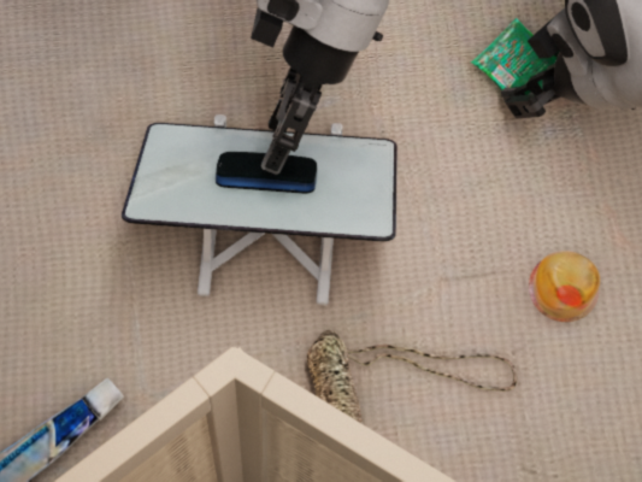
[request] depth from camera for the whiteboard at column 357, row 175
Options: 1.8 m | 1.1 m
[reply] 1.8 m
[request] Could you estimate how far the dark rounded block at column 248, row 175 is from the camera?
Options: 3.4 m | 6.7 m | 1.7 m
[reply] 1.7 m
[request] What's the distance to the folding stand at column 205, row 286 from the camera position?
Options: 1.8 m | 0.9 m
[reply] 1.8 m
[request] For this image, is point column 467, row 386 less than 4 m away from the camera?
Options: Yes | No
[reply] Yes
